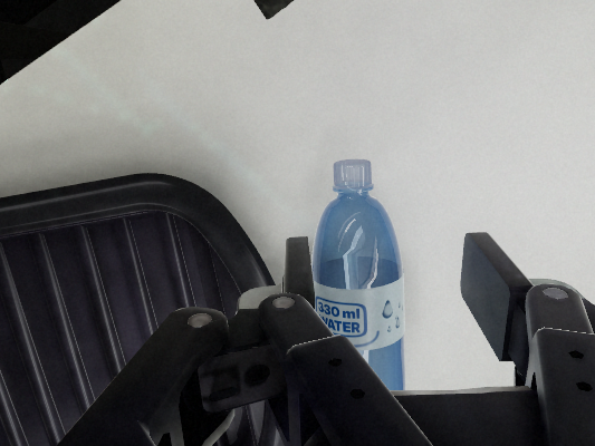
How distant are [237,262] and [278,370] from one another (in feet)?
0.271

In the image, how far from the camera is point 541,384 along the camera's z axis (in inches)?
3.73

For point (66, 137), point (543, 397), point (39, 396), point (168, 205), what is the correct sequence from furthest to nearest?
point (39, 396)
point (66, 137)
point (168, 205)
point (543, 397)

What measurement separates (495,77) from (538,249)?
75 millimetres

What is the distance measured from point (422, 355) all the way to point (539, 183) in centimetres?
8.9

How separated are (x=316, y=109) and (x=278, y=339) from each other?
0.127 m

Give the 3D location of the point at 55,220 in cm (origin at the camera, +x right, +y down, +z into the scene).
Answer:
(-8.5, -0.1, 19.8)

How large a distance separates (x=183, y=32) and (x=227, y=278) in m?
0.094

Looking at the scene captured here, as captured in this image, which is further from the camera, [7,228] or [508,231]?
[508,231]

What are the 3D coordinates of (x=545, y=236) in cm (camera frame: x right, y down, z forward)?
(10.5, 0.6, 23.6)

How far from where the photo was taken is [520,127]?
0.733 ft

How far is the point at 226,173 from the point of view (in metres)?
0.225

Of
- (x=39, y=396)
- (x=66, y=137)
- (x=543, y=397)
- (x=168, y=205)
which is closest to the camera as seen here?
(x=543, y=397)

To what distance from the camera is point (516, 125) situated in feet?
0.732

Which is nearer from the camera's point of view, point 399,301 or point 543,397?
point 543,397

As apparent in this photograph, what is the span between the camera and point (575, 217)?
9.21 inches

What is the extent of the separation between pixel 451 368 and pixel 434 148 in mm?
100

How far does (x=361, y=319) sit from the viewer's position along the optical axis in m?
0.204

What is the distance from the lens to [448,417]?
3.75 inches

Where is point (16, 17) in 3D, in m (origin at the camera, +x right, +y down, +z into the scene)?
(-0.429, -0.314, 0.857)

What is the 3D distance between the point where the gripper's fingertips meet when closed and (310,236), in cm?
6.3

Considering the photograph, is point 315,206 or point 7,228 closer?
point 7,228

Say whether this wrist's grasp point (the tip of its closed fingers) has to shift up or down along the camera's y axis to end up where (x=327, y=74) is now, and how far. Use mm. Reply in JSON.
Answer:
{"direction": "up", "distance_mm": 69}

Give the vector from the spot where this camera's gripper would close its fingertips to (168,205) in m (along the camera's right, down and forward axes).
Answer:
(-0.072, -0.017, 0.023)

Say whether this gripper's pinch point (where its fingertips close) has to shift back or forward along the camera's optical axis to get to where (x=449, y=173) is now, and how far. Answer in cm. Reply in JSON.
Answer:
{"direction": "forward", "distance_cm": 5.3}

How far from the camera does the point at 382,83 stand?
21.8cm

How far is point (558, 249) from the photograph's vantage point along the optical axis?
0.779 ft
